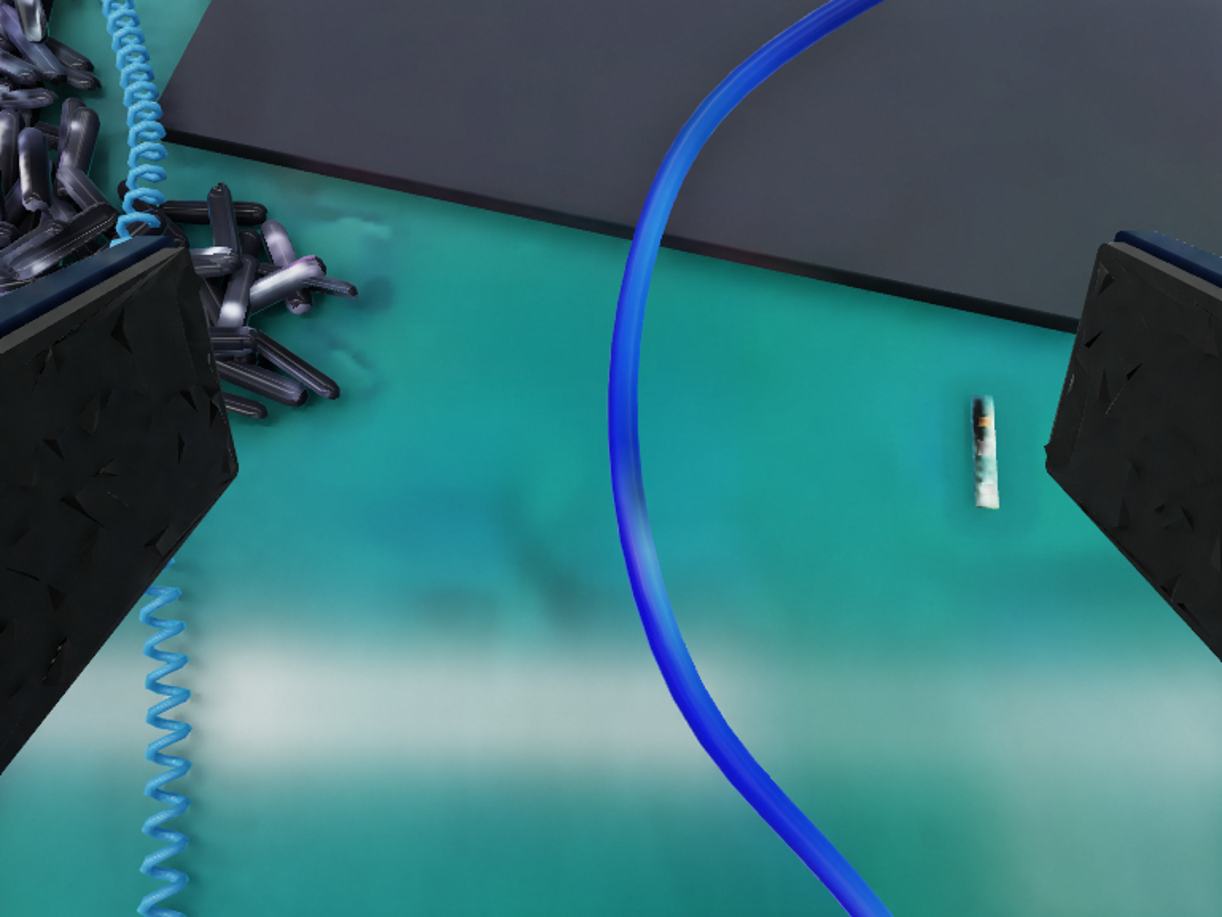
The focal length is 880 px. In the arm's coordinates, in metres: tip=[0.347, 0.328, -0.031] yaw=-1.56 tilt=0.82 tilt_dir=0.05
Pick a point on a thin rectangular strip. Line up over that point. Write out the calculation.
Thin rectangular strip: pixel (979, 432)
Spot straight below the gripper: (648, 526)
Offset right in the image ≈ 0.072 m
Offset up in the image ≈ 0.029 m
Image right, in the arm's axes = (cos(yaw), sin(yaw)) = (cos(-1.56), sin(-1.56)) = (0.011, -1.000)
Image up, in the arm's axes = (-sin(yaw), cos(yaw)) = (1.000, 0.011)
Move = offset right × image right + offset up × image up = 0.072 × (0.011, -1.000) + 0.029 × (1.000, 0.011) = (0.030, -0.072) m
New position = tip + move = (0.347, 0.328) + (0.030, -0.072) = (0.377, 0.256) m
Length of the move = √(0.030² + (-0.072)²) = 0.078 m
Lined up before moving (within 0.02 m)? 0.078 ≥ 0.02, so no
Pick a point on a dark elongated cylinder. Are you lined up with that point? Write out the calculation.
Dark elongated cylinder: pixel (29, 158)
Spot straight below the gripper: (648, 526)
Offset right in the image ≈ -0.152 m
Offset up in the image ≈ 0.103 m
Image right, in the arm's axes = (cos(yaw), sin(yaw)) = (cos(-1.56), sin(-1.56)) = (0.011, -1.000)
Image up, in the arm's axes = (-sin(yaw), cos(yaw)) = (1.000, 0.011)
Move = offset right × image right + offset up × image up = -0.152 × (0.011, -1.000) + 0.103 × (1.000, 0.011) = (0.101, 0.153) m
New position = tip + move = (0.347, 0.328) + (0.101, 0.153) = (0.448, 0.481) m
Length of the move = √(0.101² + 0.153²) = 0.183 m
Lined up (within 0.02 m)? 0.183 ≥ 0.02, so no
